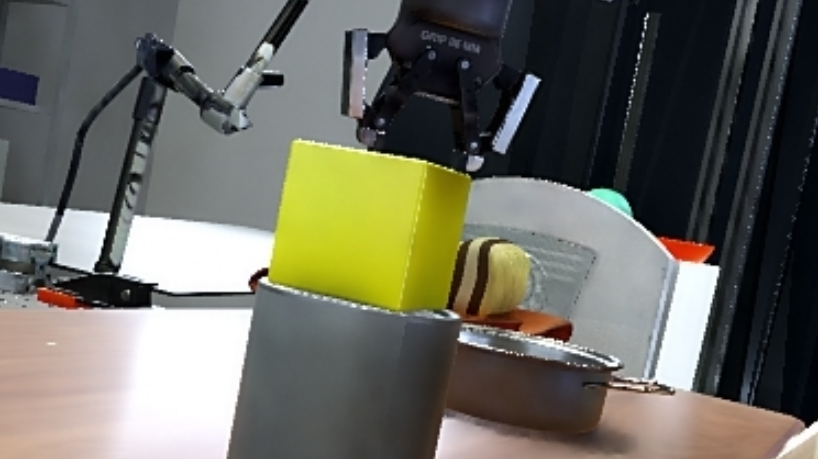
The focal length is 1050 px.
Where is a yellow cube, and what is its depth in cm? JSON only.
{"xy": [333, 209], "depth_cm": 20.1}
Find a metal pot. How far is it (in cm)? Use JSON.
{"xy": [509, 396], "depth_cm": 44.5}
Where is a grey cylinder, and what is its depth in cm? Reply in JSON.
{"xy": [355, 429], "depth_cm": 19.8}
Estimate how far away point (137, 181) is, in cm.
99.7
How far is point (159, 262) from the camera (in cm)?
139.8
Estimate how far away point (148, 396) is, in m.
0.381
